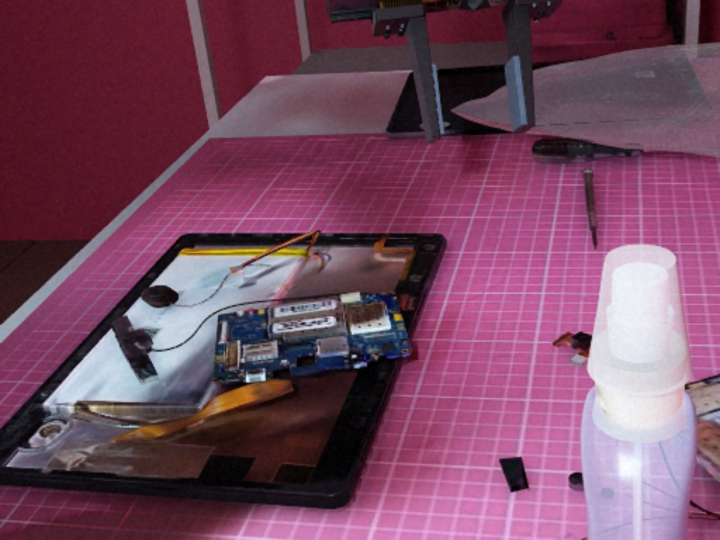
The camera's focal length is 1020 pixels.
Of the two, the precision screwdriver seen at (592, 208) and the translucent spray bottle seen at (618, 478), which is closest to the camera?
=> translucent spray bottle
Kindly provide the distance between the translucent spray bottle seen at (618, 478) and the precision screwdriver seen at (592, 208). I need it in millimetres. Digits only.
=> 385
Report the depth value at the spot at pixel (637, 6). I need it in millimetres. Digits only.
=> 1214
